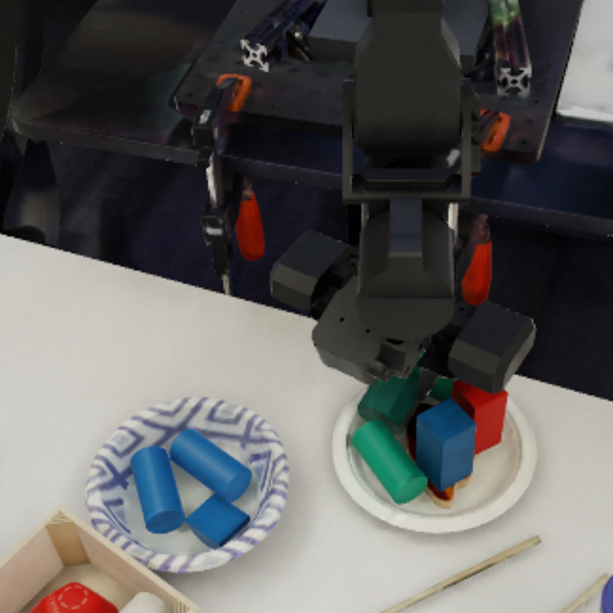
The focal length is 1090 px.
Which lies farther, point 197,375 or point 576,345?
point 576,345

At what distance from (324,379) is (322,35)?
28.8cm

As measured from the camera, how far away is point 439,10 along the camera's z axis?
607 mm

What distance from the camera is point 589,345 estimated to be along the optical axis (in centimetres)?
186.8

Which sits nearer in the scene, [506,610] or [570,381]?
[506,610]

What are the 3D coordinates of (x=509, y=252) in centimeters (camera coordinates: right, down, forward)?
(37.7, -10.0, 203.0)

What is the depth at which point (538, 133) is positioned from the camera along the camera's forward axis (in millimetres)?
842

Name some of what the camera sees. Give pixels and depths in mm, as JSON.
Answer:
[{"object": "green cylinder", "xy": [398, 477], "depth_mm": 789}]

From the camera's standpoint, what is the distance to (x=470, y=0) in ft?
3.06

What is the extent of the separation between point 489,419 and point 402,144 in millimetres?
243

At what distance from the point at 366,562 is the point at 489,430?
5.19 inches

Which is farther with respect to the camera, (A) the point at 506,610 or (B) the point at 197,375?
(B) the point at 197,375

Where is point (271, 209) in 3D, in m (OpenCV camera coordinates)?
(-0.069, -0.193, 2.154)

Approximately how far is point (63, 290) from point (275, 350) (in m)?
0.21

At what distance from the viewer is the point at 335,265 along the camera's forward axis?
0.79m

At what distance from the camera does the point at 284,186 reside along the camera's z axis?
7.208 feet

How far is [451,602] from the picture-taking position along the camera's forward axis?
2.479 feet

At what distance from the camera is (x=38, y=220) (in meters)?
1.48
